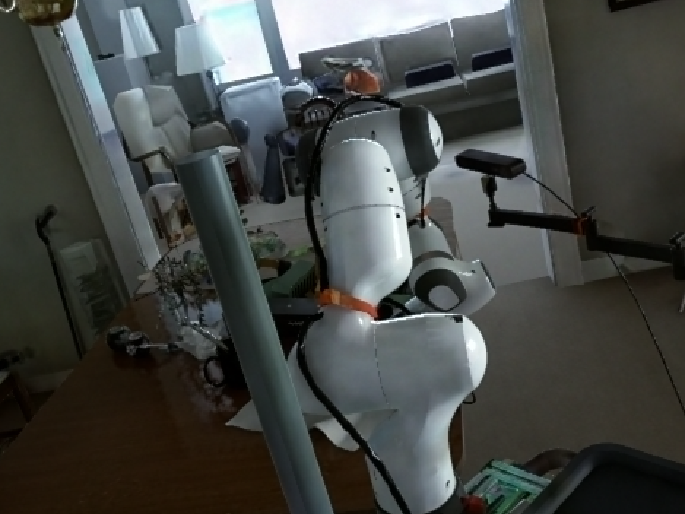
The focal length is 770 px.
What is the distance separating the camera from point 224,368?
1.713 meters

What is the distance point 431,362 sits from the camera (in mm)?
912

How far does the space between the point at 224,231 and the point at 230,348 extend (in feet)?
4.296

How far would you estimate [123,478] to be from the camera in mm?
1518

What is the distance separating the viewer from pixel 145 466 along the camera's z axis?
1537 millimetres

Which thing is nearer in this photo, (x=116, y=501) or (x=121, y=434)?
(x=116, y=501)

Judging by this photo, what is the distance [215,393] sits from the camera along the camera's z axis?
173.8 centimetres

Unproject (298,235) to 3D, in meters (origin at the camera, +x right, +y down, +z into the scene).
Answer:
(-0.147, -0.071, 2.585)

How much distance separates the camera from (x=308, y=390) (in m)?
0.947

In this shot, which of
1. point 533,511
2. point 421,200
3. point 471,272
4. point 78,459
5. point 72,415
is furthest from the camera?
point 72,415

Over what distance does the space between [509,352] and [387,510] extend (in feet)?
7.199

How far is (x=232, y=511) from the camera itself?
52.93 inches

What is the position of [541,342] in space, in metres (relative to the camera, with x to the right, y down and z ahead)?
(0.813, 0.350, 3.126)

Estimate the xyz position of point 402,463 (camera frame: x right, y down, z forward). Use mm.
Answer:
(75, 259, 965)

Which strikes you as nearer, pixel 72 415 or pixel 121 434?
pixel 121 434

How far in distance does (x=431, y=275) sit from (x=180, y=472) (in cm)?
61.3

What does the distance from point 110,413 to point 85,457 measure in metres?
0.158

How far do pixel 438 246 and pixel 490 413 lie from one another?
58.94 inches

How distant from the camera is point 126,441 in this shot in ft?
5.380

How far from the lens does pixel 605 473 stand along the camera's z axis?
3.214 ft

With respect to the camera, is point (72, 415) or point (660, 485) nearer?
point (660, 485)

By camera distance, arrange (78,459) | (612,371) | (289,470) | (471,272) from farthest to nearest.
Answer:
(612,371)
(78,459)
(471,272)
(289,470)

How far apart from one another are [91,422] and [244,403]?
0.366 meters
